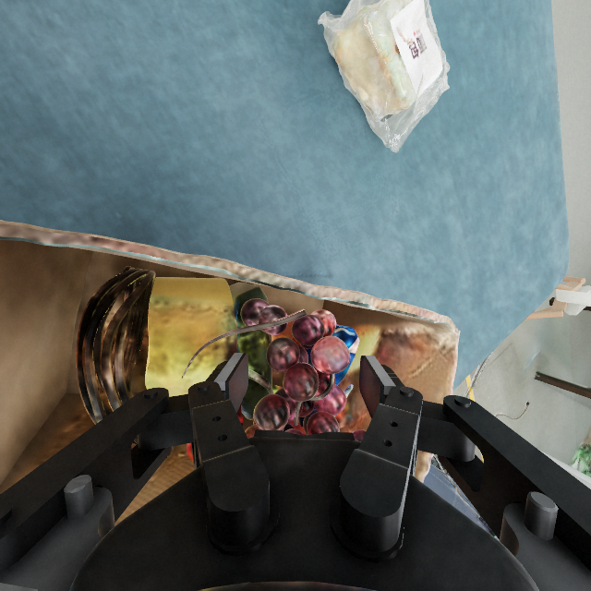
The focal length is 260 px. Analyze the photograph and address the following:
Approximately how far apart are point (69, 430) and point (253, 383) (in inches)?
4.84

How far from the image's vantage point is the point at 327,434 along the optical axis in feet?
0.267

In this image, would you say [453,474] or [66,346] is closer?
[453,474]

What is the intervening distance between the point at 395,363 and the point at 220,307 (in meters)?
0.142

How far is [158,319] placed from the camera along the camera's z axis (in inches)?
6.00

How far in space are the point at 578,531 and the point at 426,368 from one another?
0.140 m

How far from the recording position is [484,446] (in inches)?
3.05

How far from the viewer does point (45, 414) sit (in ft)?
0.569

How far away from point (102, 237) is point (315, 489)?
9.1cm

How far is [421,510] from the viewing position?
56 mm

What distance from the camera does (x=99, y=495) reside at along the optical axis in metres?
0.066

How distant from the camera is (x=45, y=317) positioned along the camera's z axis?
140mm

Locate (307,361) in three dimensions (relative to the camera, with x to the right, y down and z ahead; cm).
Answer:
(0.8, 4.3, 17.1)

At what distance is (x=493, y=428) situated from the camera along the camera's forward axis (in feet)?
0.270

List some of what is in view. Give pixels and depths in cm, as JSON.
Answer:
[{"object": "plastic wrapped bread", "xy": [404, 77], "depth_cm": 25.3}, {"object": "dark coiled cord", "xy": [92, 328], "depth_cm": 12.8}]

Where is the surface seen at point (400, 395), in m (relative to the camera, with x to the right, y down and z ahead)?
(0.041, 0.039, 0.101)

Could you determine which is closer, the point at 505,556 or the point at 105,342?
the point at 505,556

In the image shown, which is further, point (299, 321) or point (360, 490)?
point (299, 321)
